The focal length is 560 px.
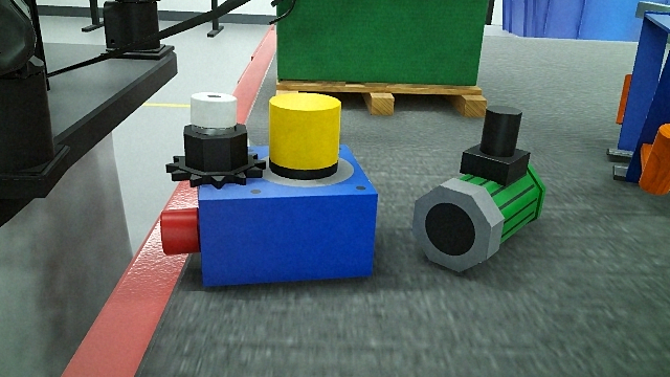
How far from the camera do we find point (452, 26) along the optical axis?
66.2 centimetres

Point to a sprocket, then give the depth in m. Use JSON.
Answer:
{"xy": [226, 167], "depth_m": 0.321}

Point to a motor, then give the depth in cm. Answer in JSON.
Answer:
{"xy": [452, 220], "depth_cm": 34.0}

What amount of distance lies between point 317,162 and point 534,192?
0.153m

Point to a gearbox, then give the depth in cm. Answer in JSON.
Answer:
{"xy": [282, 244], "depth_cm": 31.9}

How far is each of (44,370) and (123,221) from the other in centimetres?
31.7

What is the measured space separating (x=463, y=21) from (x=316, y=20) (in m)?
0.172

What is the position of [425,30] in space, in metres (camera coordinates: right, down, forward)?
(0.106, -0.185, 0.661)

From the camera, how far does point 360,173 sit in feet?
1.134

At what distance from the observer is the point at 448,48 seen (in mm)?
672

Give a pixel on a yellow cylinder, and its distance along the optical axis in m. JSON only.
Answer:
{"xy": [303, 127], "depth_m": 0.319}

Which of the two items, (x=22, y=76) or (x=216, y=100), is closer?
(x=216, y=100)

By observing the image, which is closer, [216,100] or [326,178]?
[216,100]

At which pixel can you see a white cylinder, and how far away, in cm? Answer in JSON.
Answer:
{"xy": [221, 112], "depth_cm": 31.4}

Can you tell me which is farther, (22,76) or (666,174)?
(22,76)

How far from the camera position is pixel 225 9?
54.0 centimetres

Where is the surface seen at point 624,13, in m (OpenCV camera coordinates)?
(0.832, -0.504, 1.616)

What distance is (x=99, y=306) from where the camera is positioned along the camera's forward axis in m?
0.920

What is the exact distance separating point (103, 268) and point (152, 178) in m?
1.567

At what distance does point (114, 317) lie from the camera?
0.299 meters

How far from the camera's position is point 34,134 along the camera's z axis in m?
0.496

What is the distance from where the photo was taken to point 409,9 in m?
0.650
